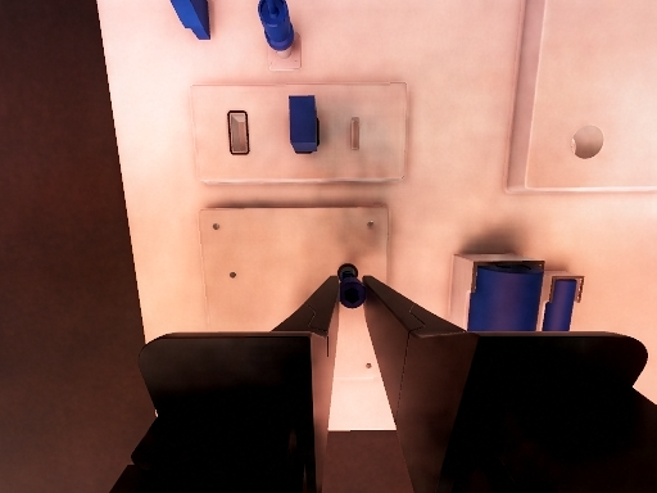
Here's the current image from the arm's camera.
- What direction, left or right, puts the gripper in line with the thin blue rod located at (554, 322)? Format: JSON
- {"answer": "right"}
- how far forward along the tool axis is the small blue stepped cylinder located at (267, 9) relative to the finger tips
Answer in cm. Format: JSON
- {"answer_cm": 3.2}
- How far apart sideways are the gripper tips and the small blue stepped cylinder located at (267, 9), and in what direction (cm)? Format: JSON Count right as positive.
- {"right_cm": -3.7}
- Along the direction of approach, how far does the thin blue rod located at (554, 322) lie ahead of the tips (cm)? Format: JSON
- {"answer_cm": 1.3}
